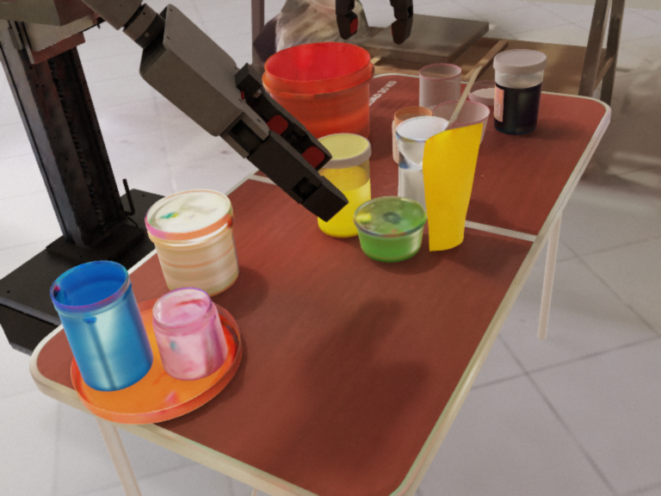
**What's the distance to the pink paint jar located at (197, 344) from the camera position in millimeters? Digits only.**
926

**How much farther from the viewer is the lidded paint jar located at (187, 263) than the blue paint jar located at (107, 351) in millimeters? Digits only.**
154

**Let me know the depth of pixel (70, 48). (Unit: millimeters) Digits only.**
1485

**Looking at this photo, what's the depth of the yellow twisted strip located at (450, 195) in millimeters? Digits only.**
1117

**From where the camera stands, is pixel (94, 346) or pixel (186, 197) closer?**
pixel (94, 346)

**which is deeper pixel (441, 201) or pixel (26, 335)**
pixel (26, 335)

